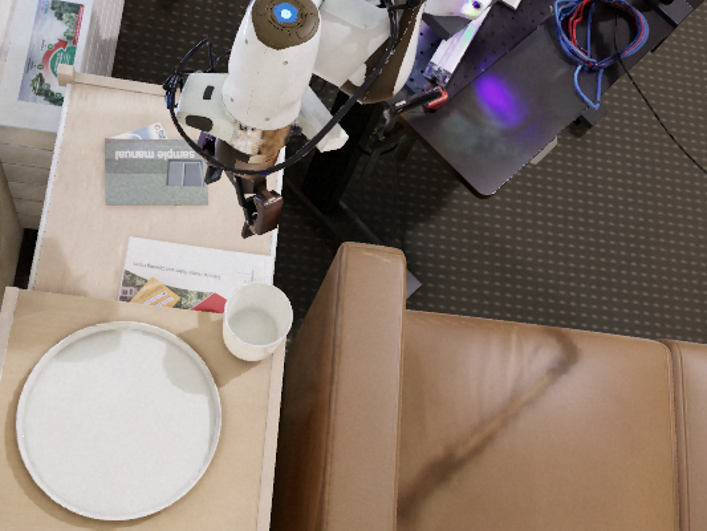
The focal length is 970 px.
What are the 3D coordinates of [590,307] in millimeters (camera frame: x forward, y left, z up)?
(2327, -569, -100)

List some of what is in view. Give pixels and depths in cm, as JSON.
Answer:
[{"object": "white mug", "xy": [271, 321], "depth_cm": 136.9}, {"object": "white plate", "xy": [98, 389], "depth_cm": 129.1}, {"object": "grey booklet", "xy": [167, 174], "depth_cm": 146.2}]

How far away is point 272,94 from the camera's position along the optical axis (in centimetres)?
99.4

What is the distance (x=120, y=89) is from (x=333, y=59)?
0.578 meters

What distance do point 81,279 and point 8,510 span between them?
0.337 metres

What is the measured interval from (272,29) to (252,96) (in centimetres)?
8.0

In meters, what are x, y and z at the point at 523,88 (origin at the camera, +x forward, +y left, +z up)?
(1.610, -0.282, 0.294)

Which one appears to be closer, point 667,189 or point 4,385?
point 4,385

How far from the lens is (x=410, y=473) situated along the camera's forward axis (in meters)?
1.634

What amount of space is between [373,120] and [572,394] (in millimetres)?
618

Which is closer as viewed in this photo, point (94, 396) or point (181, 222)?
point (94, 396)

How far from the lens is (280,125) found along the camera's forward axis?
1.044 m

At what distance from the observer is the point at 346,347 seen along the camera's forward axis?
142.9 centimetres

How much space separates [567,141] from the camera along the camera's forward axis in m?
2.484

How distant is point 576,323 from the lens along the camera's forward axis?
7.559 feet

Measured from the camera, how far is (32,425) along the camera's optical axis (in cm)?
125.8

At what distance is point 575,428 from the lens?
5.576 ft
